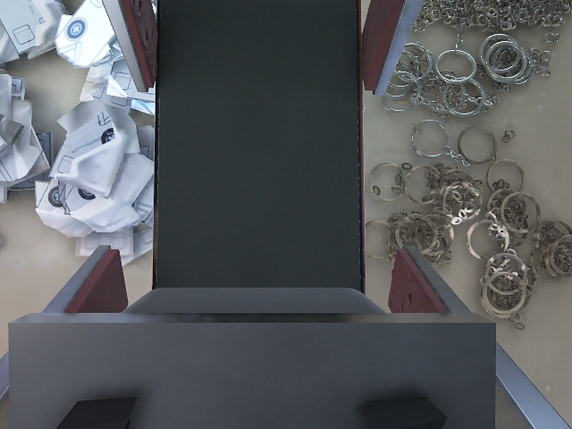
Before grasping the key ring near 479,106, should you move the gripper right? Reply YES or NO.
YES
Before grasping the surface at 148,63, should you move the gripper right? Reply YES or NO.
NO
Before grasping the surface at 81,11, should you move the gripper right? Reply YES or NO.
NO
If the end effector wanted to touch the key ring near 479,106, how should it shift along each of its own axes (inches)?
Right by 5.6in, then up by 1.1in, then forward by 5.9in
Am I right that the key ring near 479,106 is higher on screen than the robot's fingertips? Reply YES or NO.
YES
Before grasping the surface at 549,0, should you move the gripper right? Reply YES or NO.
YES
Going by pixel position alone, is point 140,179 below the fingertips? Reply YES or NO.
NO
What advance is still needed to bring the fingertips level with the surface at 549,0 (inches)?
Roughly 7.3in
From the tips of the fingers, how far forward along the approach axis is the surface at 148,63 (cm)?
Roughly 3.0cm
